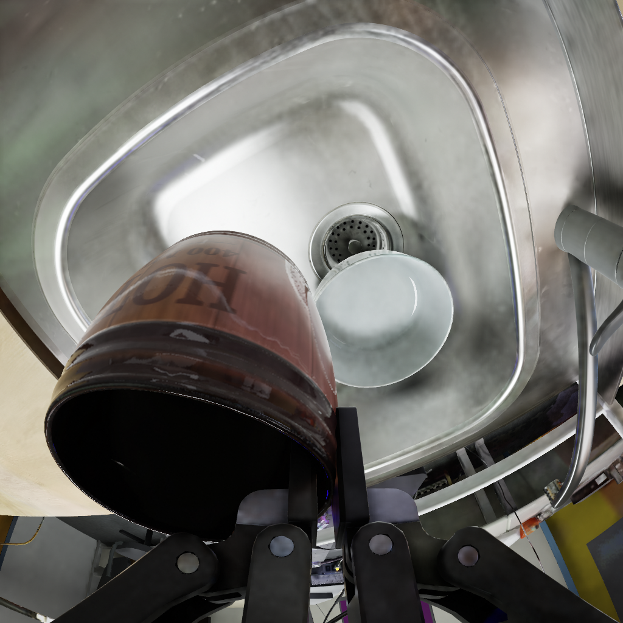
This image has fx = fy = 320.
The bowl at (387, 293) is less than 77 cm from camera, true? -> yep
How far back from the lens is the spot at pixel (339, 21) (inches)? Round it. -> 5 in
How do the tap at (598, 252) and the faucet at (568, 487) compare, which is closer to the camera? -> the tap
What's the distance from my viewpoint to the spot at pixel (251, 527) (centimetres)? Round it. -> 6 cm
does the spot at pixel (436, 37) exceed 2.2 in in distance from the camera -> yep
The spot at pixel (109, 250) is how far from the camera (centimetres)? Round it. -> 27 cm
